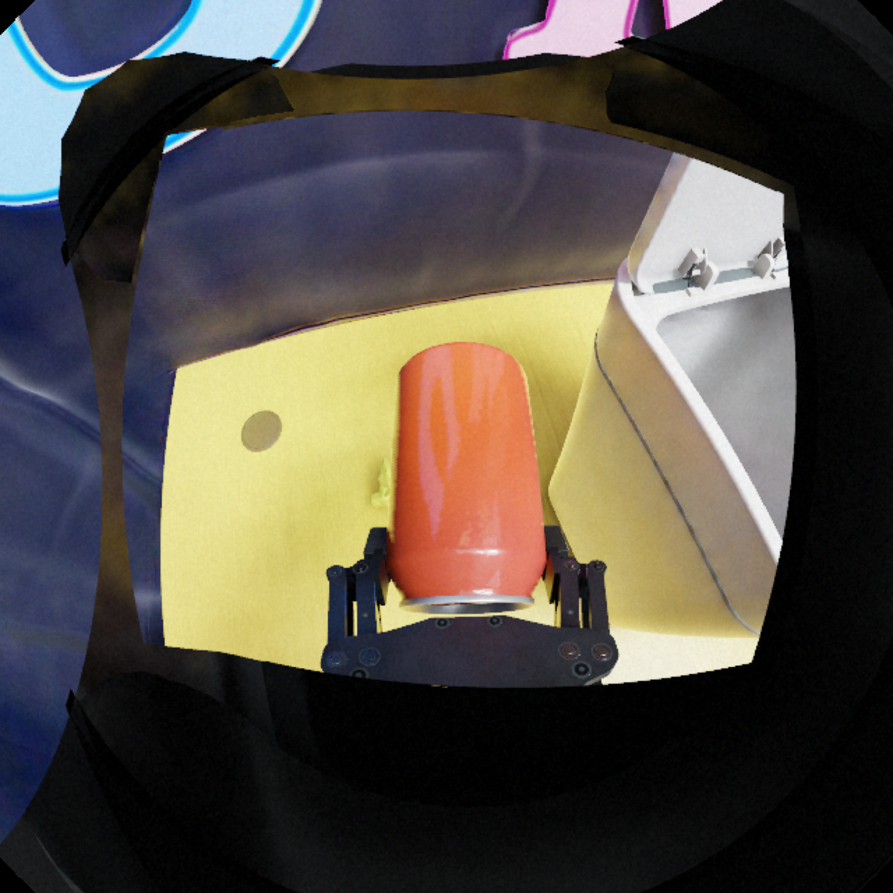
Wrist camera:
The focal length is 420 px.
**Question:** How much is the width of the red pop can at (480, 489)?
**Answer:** roughly 6.0 cm

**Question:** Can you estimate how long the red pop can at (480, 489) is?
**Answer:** roughly 12.2 cm

